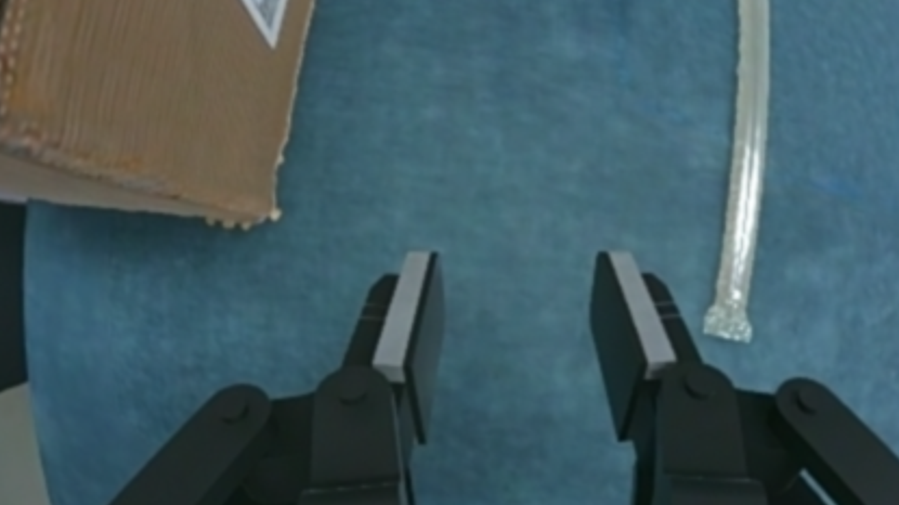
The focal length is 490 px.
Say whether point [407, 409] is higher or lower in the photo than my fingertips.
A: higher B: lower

B

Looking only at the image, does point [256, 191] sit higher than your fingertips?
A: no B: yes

B

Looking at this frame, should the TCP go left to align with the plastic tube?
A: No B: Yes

A

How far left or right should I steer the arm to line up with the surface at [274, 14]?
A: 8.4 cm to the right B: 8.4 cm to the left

B

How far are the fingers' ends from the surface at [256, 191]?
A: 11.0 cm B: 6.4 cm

A

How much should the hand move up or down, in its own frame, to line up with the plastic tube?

0.4 cm up

